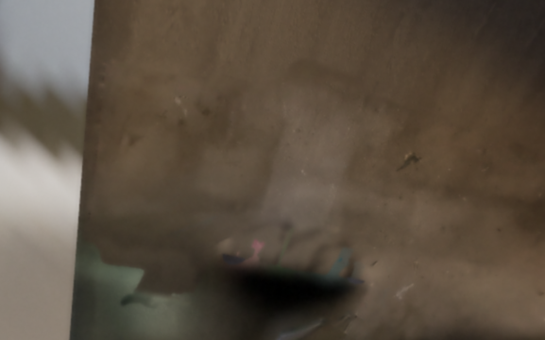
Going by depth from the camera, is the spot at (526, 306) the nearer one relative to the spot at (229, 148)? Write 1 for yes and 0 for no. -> 0
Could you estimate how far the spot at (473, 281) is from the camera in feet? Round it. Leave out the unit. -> 6
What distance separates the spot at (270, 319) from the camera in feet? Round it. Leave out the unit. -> 6
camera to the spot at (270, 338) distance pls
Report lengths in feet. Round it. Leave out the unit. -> 7
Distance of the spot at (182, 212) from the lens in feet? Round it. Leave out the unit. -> 5
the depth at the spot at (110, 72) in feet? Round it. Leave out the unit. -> 5
